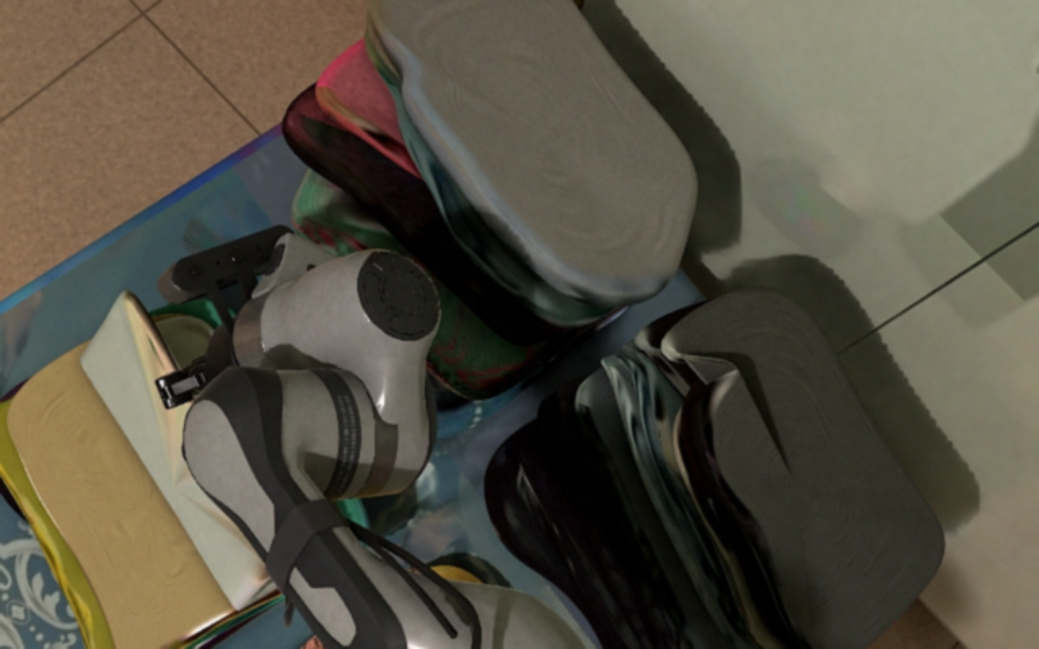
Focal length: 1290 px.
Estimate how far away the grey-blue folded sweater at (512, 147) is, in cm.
119.5
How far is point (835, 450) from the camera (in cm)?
117.3
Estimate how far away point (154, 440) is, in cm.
122.1
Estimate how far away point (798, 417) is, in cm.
116.1
